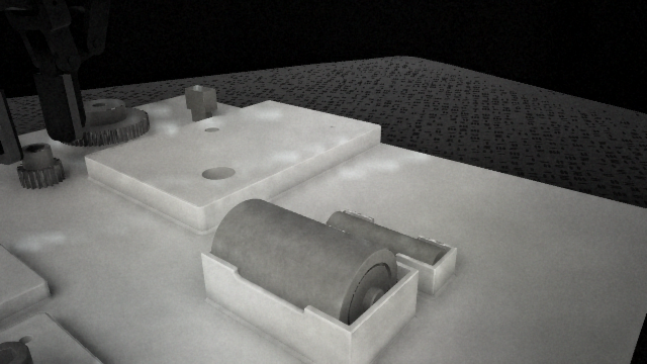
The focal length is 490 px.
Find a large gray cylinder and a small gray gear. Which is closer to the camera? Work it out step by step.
Large gray cylinder: at (301, 278), depth ≈ 15.1 cm
Small gray gear: at (30, 176), depth ≈ 26.8 cm
Comparison: 15.1 < 26.8
Closer to the camera: large gray cylinder
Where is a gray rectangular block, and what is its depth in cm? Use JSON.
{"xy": [204, 106], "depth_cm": 36.4}
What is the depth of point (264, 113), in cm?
35.1
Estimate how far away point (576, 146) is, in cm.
34.1
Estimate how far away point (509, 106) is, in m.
0.429
